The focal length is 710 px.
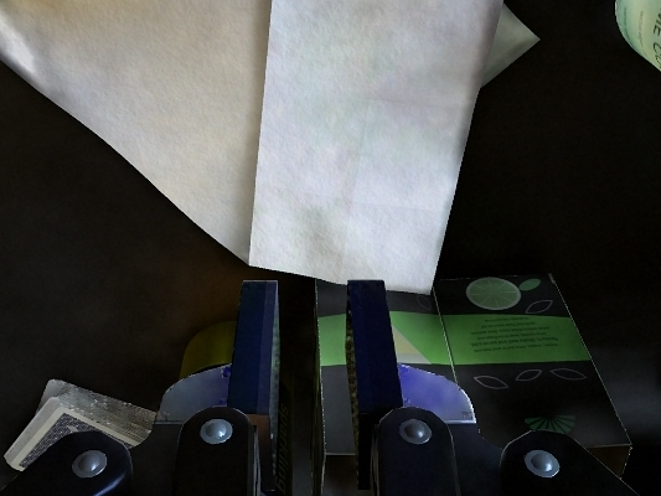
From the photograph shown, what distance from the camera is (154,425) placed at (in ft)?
0.386

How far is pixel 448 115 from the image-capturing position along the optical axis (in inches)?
11.22

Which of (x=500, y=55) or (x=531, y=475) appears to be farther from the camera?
(x=500, y=55)

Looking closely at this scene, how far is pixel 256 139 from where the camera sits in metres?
0.297

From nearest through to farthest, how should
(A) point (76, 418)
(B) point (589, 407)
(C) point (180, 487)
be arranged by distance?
(C) point (180, 487), (B) point (589, 407), (A) point (76, 418)

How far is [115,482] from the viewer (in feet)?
0.334

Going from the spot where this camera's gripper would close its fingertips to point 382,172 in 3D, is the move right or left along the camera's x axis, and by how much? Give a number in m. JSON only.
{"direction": "right", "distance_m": 0.025}

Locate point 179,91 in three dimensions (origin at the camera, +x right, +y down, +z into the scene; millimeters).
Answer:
(-61, -64, 284)

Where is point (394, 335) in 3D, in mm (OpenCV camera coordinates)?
(28, 37, 303)

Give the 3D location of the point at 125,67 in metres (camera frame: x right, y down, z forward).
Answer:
(-0.081, -0.072, 0.278)

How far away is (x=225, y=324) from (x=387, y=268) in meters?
0.088

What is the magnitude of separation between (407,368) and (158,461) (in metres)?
0.047

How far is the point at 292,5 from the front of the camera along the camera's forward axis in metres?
0.261

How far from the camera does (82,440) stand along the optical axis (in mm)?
107

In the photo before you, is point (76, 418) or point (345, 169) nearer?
point (345, 169)

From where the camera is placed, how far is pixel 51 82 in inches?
11.07

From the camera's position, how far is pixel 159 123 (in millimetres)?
292

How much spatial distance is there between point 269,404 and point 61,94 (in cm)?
21.3

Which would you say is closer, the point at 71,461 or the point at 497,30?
the point at 71,461

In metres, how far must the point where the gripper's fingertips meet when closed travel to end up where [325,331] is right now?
0.150

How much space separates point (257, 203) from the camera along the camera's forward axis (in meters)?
0.308

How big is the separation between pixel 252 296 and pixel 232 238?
18.7cm

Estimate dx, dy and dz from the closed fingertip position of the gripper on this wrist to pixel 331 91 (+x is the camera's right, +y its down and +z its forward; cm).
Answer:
(0.4, -7.7, 12.6)

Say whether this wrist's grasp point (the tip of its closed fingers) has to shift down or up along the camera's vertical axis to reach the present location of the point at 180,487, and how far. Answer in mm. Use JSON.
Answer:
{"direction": "down", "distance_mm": 19}

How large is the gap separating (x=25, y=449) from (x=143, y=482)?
1.059 ft

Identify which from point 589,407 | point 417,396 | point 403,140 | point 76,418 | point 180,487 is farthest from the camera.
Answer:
point 76,418

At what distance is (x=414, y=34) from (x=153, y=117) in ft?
0.365
